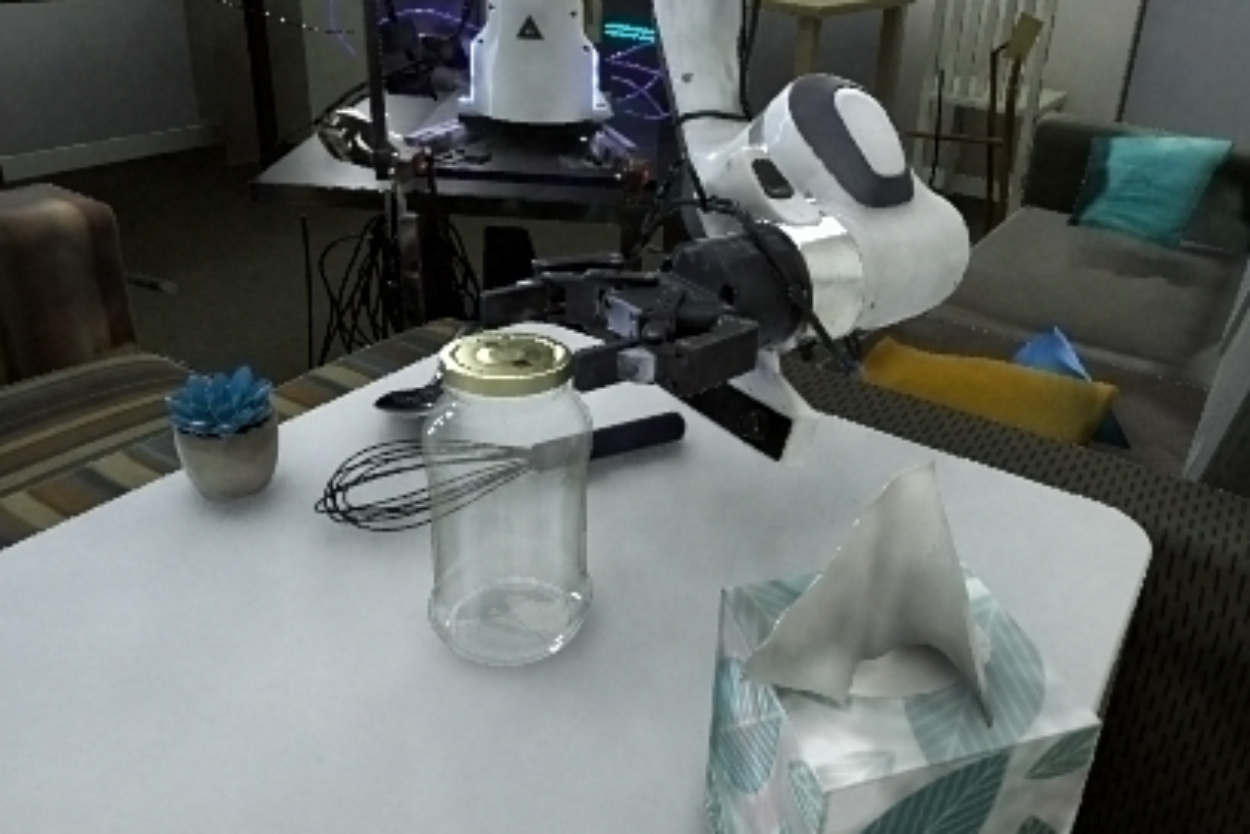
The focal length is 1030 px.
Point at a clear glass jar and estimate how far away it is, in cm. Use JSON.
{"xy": [484, 447], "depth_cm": 50.3}
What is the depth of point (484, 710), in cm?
53.1
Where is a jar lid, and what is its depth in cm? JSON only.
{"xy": [527, 371], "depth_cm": 50.7}
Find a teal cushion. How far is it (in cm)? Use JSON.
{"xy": [1159, 209], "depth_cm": 191.8}
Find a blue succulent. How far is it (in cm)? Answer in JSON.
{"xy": [212, 456], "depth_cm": 65.1}
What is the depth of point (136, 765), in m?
0.483
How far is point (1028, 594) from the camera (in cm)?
65.9
